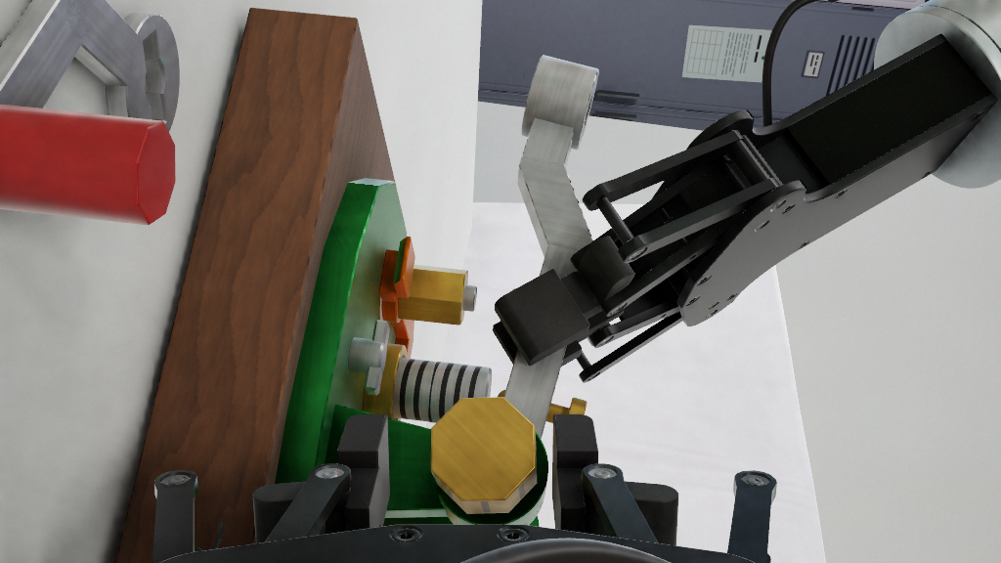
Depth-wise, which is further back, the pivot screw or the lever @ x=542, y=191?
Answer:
the lever
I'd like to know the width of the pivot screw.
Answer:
2.0 centimeters
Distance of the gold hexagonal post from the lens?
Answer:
28.3 centimeters
